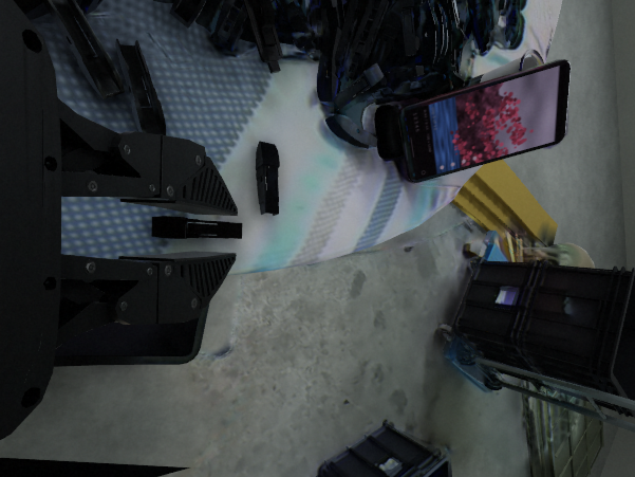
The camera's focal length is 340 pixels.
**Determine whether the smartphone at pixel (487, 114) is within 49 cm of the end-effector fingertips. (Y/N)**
Y

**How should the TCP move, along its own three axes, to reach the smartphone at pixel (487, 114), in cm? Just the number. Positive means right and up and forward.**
(20.5, 11.3, 13.1)

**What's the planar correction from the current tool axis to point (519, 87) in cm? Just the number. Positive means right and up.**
(23.0, 13.4)

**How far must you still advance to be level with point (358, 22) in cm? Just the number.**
9.9

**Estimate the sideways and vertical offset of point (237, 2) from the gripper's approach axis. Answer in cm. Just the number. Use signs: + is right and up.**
(0.8, 15.0)

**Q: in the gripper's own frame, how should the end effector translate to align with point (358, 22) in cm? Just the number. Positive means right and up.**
(8.5, 18.3)

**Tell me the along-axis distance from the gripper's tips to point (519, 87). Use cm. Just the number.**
12.3

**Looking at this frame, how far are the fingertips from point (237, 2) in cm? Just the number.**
15.1

